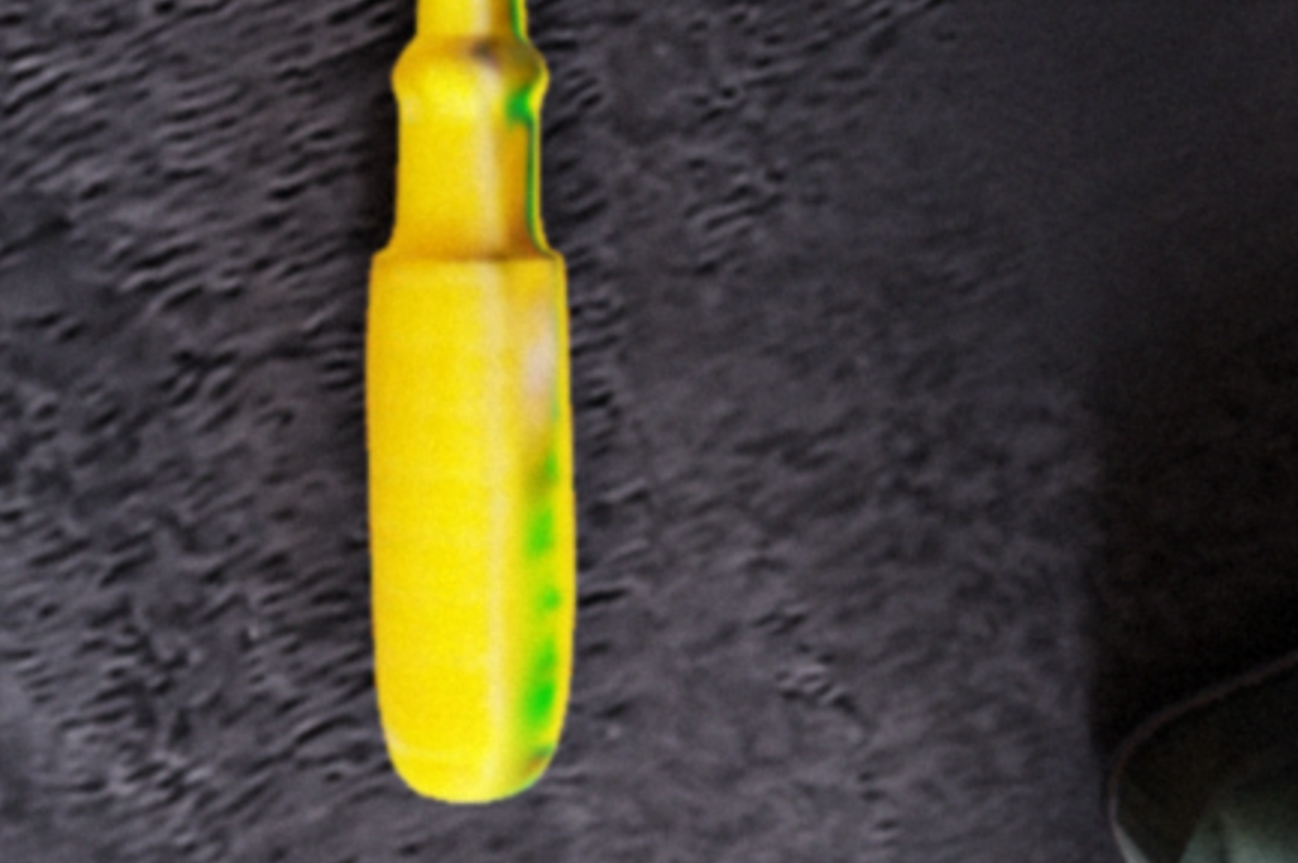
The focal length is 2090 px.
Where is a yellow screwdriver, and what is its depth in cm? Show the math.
Pixel: (427, 406)
Edges: (372, 265), (563, 259)
Span in pixels = √((563 − 372)² + (265 − 259)²) = 191 px
Actual span ≈ 1.5 cm
Depth = focal length × actual span ÷ span in pixels = 2090 × 1.5 ÷ 191 = 16.4 cm
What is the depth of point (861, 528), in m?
0.181
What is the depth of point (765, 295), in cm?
17.8
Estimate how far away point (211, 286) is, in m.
0.176
